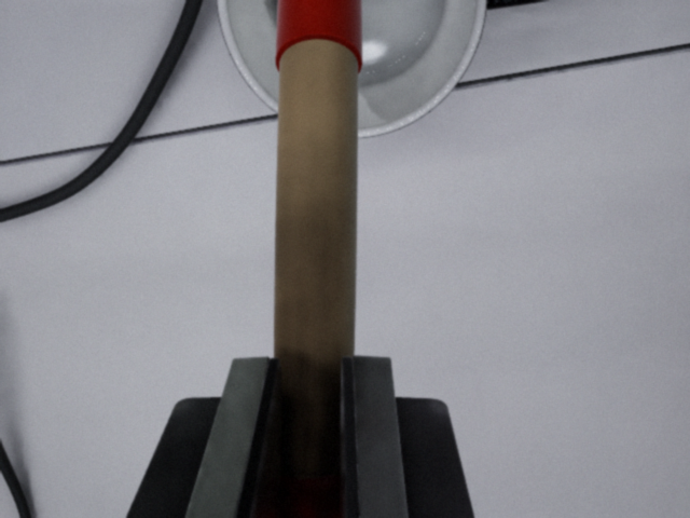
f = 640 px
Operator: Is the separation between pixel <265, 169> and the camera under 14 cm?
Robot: Nope.
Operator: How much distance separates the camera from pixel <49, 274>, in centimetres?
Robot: 34.4
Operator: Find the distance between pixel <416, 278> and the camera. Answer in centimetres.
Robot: 33.6
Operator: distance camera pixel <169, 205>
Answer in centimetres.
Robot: 32.5
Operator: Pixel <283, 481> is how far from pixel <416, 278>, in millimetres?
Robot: 254
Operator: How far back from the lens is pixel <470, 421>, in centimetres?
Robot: 37.2
